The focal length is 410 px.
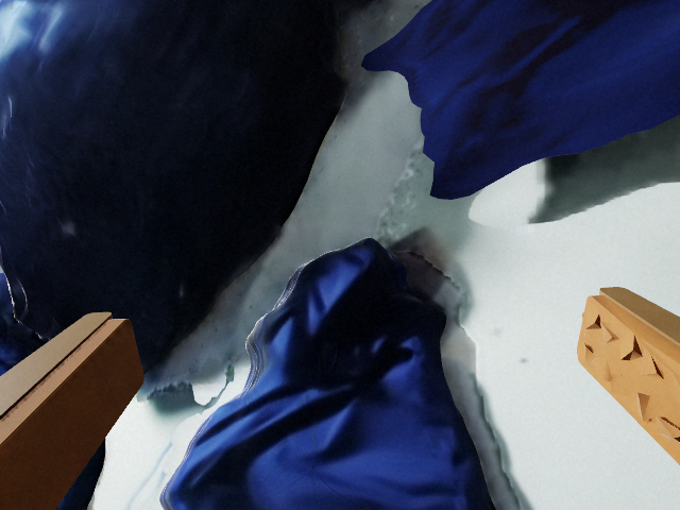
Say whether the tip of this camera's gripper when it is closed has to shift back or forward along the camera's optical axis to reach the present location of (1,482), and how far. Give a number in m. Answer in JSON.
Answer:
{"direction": "back", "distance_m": 0.028}

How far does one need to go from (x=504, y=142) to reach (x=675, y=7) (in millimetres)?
164

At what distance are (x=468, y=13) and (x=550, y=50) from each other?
0.105 metres

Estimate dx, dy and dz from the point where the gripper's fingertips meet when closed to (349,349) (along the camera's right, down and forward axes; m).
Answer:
(0.007, 0.087, 0.371)

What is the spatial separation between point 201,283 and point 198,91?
0.960 ft

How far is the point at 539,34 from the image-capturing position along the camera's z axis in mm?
393

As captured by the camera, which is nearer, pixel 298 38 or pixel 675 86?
pixel 675 86

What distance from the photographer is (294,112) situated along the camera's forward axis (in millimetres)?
612

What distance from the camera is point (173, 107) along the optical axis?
1.842 ft

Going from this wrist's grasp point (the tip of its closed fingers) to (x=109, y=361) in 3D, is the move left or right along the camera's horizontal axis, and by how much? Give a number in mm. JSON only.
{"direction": "left", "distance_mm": 36}

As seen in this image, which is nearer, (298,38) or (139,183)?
(139,183)

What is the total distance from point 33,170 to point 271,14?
377 millimetres

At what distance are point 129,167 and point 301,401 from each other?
0.374 meters

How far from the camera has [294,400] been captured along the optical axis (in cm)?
45.5

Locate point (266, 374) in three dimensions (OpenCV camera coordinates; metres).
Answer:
(-0.087, 0.141, 0.484)

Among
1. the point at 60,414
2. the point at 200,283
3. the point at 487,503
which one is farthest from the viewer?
the point at 200,283

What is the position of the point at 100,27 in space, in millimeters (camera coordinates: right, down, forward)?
(-308, -293, 526)

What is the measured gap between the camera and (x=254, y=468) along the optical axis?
0.457m

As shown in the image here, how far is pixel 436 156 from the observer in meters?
0.419

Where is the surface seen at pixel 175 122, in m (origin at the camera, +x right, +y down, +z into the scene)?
(-0.222, -0.179, 0.553)

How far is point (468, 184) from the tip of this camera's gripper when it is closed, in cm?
37.0

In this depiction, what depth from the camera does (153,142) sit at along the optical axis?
0.543 metres

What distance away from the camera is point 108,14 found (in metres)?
0.523

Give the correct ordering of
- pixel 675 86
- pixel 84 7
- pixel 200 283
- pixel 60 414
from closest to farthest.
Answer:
1. pixel 60 414
2. pixel 675 86
3. pixel 84 7
4. pixel 200 283

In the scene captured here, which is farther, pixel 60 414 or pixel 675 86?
pixel 675 86

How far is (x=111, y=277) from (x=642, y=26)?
2.269 feet

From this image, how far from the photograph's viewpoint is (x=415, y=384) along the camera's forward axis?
1.300 ft
